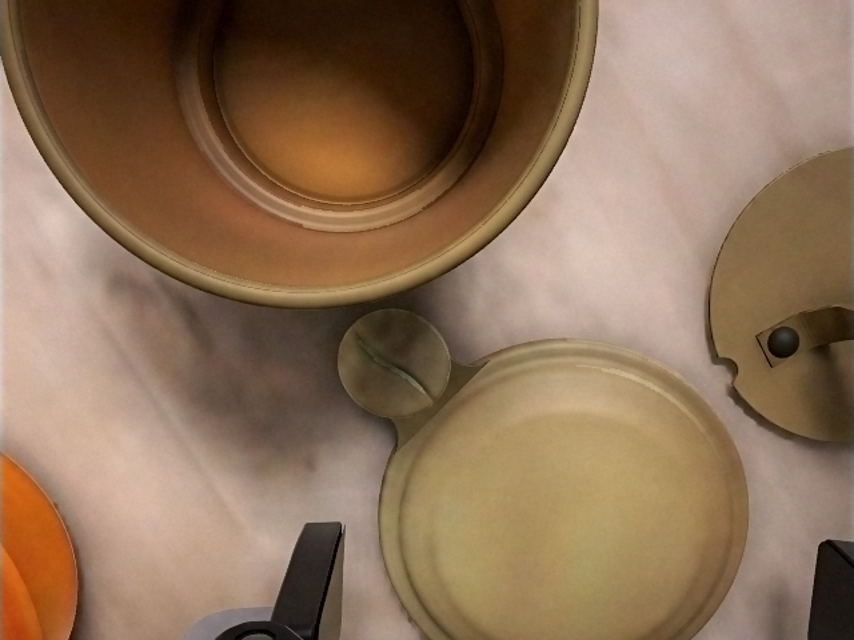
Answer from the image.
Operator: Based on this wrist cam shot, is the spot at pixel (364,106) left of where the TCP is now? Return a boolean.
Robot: true
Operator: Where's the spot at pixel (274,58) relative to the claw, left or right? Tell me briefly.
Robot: Left for the spot at pixel (274,58).
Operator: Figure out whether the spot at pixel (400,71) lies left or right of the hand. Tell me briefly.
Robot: That's left.
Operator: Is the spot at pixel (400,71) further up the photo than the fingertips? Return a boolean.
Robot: True.
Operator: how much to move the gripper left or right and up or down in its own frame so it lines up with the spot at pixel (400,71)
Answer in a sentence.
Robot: The gripper should go 3.2 cm to the left and 9.2 cm up.
